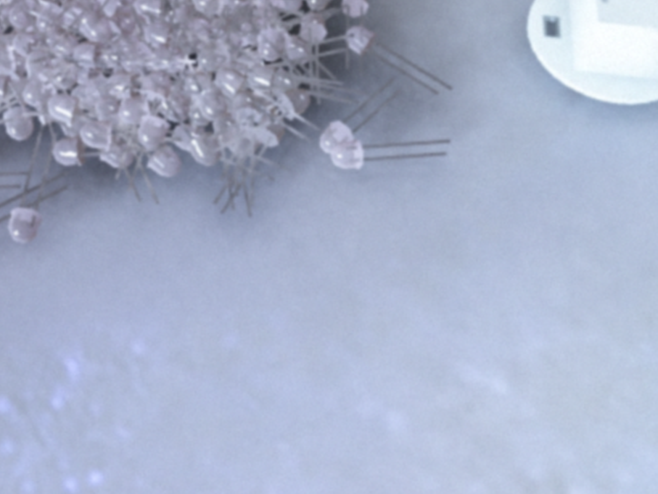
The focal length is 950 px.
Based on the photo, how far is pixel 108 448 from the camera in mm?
142

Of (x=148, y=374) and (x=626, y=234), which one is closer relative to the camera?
(x=148, y=374)

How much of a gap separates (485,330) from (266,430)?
0.039m

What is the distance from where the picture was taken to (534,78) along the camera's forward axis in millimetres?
185

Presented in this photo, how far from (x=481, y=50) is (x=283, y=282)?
65mm

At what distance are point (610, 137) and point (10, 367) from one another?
0.114 metres

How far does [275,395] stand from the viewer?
148mm

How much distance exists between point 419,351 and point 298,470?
0.090 ft

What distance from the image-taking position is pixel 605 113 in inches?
7.16

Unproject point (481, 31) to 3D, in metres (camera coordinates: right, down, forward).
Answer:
(0.030, -0.043, 0.189)

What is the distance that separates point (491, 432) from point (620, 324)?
30 mm

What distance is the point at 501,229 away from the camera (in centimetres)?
16.7

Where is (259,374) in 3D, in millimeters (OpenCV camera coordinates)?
(-11, 20, 150)

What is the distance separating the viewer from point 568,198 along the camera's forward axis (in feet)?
0.563

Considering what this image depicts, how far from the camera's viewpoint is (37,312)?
0.151 meters

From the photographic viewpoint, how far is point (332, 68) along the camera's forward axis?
18.1 cm

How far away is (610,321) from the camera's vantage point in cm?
16.1

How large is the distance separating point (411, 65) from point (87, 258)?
0.228ft

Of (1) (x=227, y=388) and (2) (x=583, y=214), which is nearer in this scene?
(1) (x=227, y=388)

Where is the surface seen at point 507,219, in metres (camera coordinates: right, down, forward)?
(0.031, -0.005, 0.168)

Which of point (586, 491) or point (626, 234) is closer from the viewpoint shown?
point (586, 491)
